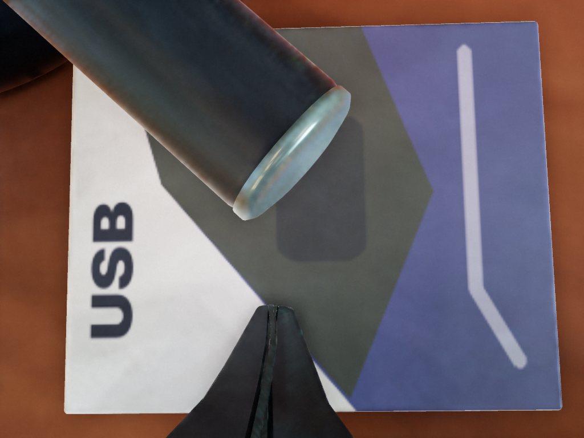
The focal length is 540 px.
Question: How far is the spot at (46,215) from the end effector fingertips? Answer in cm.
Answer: 9.8 cm.

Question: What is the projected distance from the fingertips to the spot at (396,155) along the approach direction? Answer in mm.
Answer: 37 mm.

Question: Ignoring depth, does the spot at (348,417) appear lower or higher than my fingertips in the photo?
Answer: Lower.

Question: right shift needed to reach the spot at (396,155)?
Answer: Yes.

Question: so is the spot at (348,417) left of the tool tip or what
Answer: No.

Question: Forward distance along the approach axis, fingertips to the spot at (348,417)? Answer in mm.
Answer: 22 mm.

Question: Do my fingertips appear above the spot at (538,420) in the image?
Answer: Yes.

